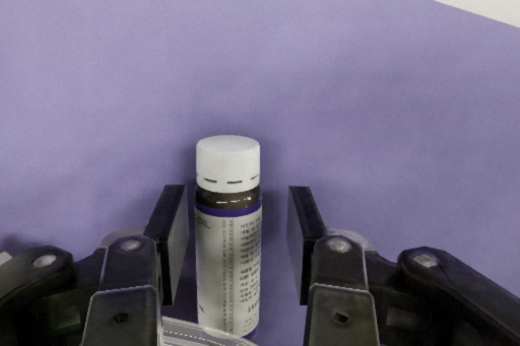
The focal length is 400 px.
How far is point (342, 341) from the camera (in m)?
0.062
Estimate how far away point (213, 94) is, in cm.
14.2
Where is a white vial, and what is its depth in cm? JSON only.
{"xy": [223, 229], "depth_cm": 13.1}
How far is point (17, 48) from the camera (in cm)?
13.6
